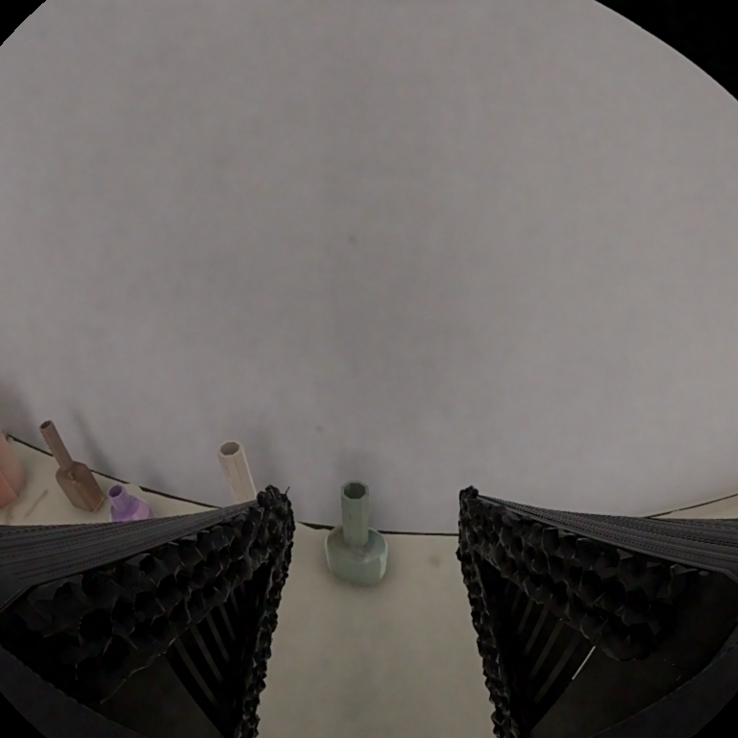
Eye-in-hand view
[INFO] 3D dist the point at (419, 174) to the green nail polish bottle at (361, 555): 17.2 cm
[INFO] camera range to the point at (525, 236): 11.3 cm
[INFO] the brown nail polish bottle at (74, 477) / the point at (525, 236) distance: 30.4 cm
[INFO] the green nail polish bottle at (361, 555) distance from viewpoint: 15.3 cm
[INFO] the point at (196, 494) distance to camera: 20.7 cm
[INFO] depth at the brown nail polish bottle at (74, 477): 16.8 cm
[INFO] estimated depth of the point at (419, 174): 10.7 cm
